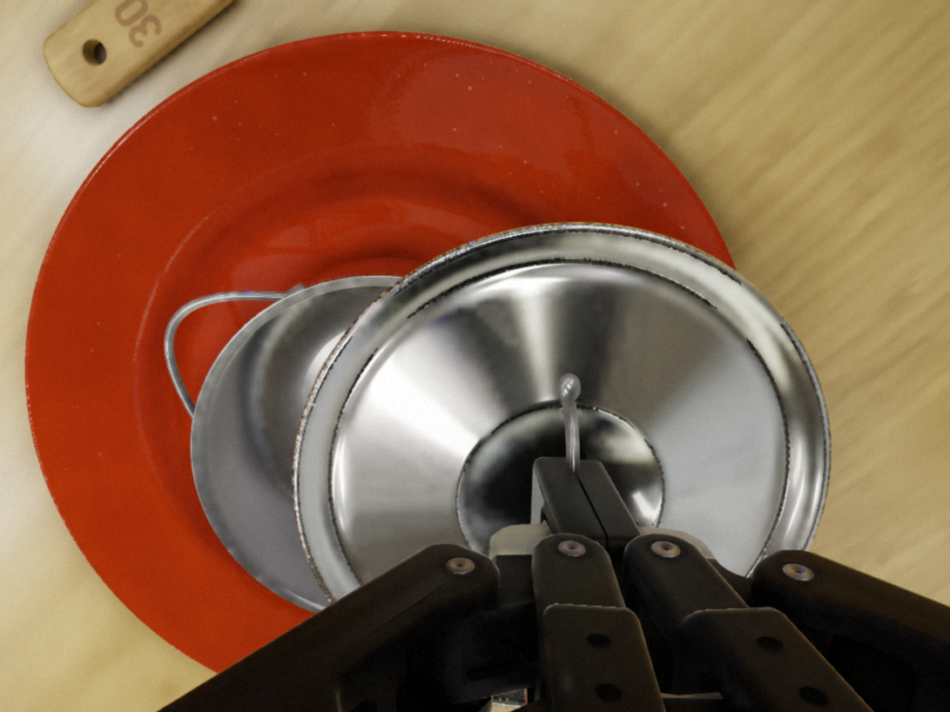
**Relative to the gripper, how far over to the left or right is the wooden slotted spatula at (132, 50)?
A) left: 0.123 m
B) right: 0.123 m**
A) left: 0.123 m

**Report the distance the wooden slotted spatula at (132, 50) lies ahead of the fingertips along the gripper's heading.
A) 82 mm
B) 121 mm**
B) 121 mm

